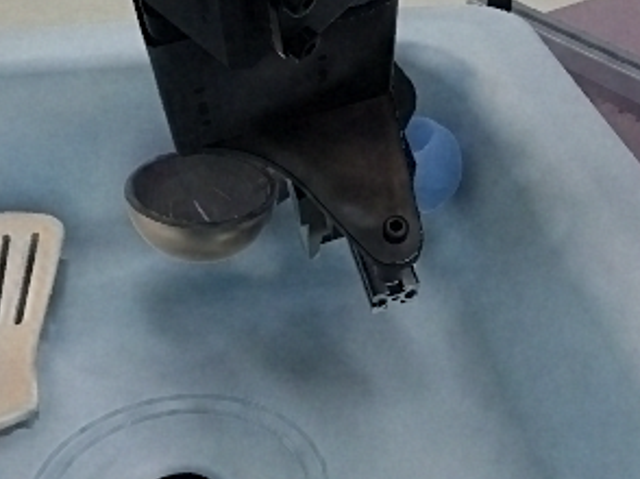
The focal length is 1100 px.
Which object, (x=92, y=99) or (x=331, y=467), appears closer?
(x=331, y=467)

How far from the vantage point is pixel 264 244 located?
12.88 inches

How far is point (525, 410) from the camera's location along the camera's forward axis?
0.251 m

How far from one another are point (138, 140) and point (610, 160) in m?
0.132

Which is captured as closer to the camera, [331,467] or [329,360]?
[331,467]

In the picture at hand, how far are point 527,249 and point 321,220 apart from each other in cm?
4.7

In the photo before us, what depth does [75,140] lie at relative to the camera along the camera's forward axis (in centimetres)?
30.7

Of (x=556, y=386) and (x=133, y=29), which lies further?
(x=133, y=29)

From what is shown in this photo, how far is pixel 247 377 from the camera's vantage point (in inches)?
11.02

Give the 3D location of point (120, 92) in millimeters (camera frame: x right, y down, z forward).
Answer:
(-54, -40, 302)

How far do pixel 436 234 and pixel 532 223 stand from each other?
7.1 centimetres

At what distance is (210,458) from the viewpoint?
26.1 centimetres

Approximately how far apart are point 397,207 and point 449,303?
0.286 ft

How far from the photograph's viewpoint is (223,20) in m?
0.165

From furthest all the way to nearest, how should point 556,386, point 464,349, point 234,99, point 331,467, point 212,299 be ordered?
point 212,299, point 464,349, point 331,467, point 556,386, point 234,99

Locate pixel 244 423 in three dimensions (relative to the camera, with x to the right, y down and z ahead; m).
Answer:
(-0.018, 0.044, 0.270)

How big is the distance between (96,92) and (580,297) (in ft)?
0.482

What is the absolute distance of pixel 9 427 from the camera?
0.266 metres

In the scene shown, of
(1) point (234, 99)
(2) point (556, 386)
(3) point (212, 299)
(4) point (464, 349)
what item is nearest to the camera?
(1) point (234, 99)

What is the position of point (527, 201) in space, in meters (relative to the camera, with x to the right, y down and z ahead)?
(0.047, -0.009, 0.250)

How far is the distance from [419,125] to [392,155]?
7.4 cm

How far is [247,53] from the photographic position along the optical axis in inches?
6.81

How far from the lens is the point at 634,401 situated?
0.201 m
